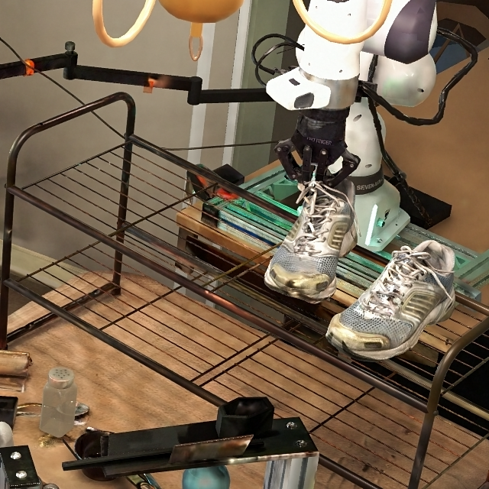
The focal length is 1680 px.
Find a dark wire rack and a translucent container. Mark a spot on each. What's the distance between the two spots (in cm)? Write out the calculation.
Dark wire rack: pixel (279, 307), depth ≈ 279.4 cm
Translucent container: pixel (64, 415), depth ≈ 263.2 cm
Gap in the image plane ≈ 37.6 cm
Depth gap = 279.4 - 263.2 = 16.2 cm
Straight-line distance = sqrt(gap in the image plane^2 + depth gap^2) = sqrt(37.6^2 + 16.2^2) = 40.9 cm
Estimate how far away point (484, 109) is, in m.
3.725
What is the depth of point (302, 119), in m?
2.474
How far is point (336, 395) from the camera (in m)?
2.845
